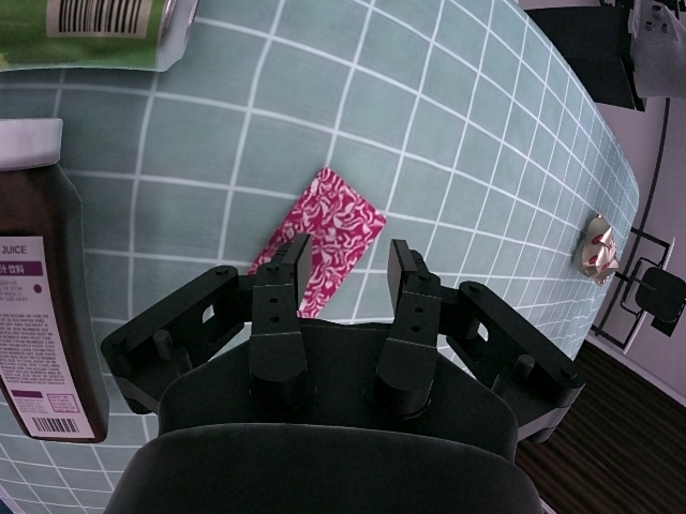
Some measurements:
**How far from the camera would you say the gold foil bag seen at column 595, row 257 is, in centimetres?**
The gold foil bag seen at column 595, row 257 appears at a camera distance of 35.2 cm.

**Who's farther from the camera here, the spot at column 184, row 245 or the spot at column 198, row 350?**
Of the spot at column 184, row 245 and the spot at column 198, row 350, the camera is farther from the spot at column 184, row 245.

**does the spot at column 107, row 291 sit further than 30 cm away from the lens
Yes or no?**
no

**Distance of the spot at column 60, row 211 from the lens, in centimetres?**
Looking through the camera, the spot at column 60, row 211 is about 8.4 cm away.

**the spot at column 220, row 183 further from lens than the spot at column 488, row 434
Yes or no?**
yes

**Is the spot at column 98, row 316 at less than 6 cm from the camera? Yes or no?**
no

